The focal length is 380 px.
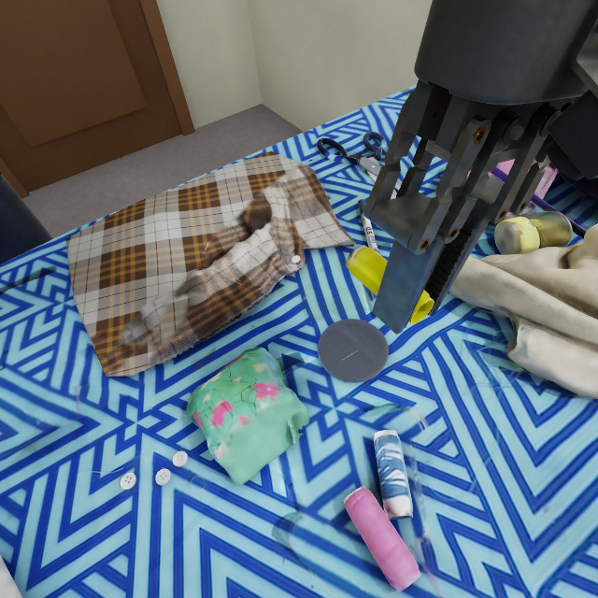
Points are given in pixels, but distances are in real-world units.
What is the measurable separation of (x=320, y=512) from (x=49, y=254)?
1.372ft

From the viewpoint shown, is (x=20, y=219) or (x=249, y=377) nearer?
(x=249, y=377)

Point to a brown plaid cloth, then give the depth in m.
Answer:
(203, 274), 0.408 m

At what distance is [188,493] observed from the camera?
0.291m

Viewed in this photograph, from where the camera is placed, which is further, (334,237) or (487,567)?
(334,237)

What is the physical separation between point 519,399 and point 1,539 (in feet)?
1.359

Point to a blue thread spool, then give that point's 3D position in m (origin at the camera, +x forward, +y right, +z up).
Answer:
(390, 443), at (0.284, 0.068, -0.107)

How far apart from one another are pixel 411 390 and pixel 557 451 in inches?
4.48

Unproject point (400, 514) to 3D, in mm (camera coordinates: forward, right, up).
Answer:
(257, 68, -145)

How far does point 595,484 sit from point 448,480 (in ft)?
0.340

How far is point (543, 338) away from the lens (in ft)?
1.022

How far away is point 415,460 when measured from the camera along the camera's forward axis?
0.295m

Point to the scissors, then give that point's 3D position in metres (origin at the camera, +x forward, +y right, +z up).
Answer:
(371, 167), at (0.510, 0.097, 0.175)

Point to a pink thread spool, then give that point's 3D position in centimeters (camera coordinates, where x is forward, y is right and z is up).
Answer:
(377, 541), at (24.7, 5.1, -15.7)

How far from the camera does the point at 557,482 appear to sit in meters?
0.280

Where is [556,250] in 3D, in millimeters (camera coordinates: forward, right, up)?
(361, 243, 45)

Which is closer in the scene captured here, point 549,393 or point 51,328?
point 549,393

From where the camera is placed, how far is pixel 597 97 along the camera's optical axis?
11.6 cm

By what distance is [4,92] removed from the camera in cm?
153.0

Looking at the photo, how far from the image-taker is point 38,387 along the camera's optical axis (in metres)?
0.353

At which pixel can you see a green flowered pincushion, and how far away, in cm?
[239,431], 28.2 cm

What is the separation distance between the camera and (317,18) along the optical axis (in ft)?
4.977
